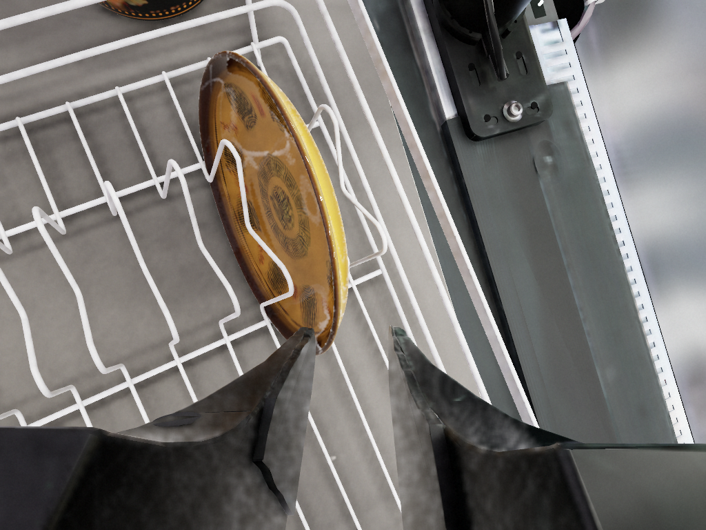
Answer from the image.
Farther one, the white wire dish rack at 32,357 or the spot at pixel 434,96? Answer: spot at pixel 434,96
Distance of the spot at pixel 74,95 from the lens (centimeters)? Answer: 24.8
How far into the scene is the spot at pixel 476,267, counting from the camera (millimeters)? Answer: 298
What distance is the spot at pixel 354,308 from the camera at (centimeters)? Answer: 26.9
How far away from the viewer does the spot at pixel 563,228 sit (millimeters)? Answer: 295
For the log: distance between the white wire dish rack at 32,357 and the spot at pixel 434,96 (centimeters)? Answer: 29.9
